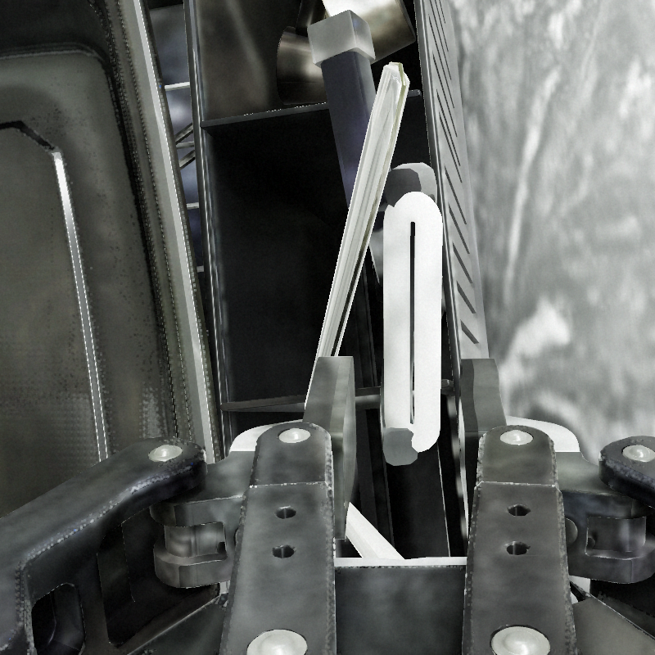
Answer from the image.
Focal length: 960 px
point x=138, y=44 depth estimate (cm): 23.6
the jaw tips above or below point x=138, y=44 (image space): below
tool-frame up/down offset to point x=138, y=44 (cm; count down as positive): -6.9
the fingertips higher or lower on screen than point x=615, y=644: higher
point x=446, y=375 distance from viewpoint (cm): 37.1
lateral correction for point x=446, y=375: right
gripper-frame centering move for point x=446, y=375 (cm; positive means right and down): (1.3, 5.9)
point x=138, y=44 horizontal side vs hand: left
